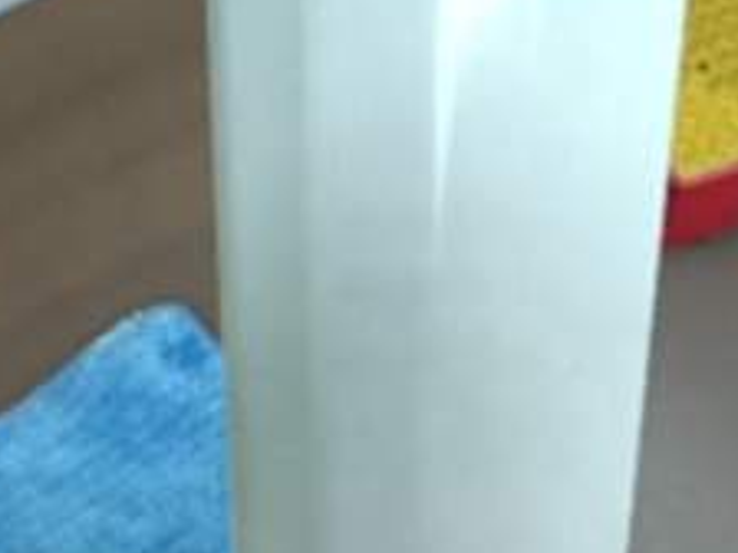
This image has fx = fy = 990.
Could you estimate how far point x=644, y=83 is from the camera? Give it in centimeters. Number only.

6.3

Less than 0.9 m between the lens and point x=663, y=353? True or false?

True.

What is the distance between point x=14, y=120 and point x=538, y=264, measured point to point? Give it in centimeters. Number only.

42.8

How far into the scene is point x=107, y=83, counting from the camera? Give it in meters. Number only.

0.460

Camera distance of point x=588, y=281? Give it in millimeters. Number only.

64

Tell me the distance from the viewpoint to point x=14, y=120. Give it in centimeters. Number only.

45.0

